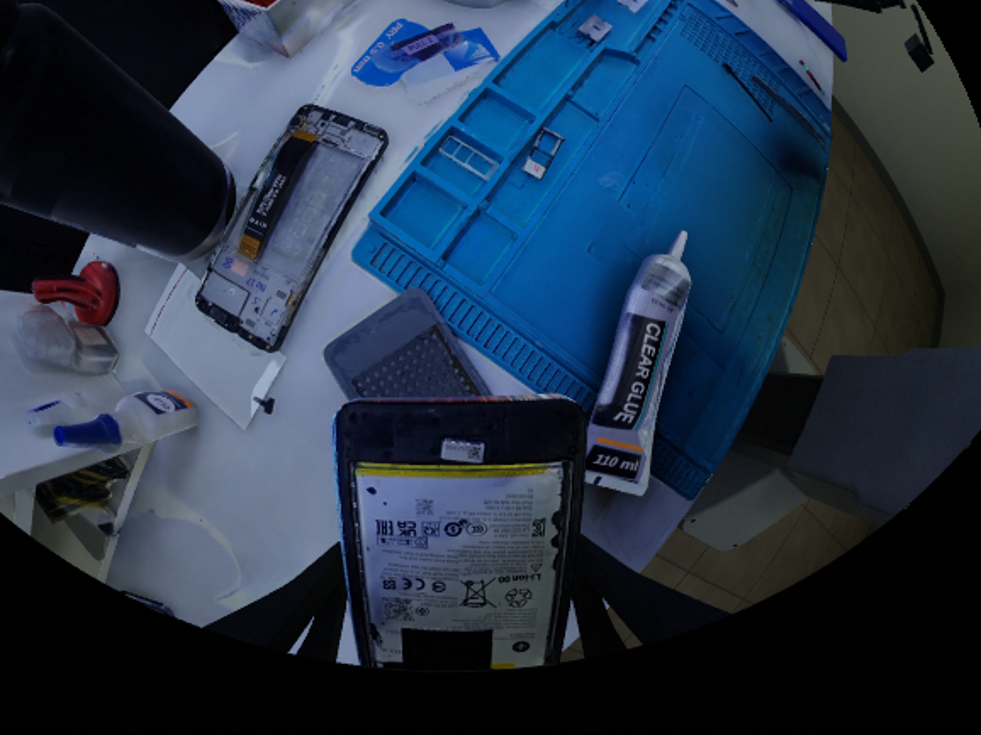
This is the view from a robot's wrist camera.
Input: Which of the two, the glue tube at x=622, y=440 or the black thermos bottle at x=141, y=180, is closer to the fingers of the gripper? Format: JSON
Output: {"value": "glue tube"}
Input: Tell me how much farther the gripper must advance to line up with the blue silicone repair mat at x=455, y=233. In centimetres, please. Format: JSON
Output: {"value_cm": 13.2}
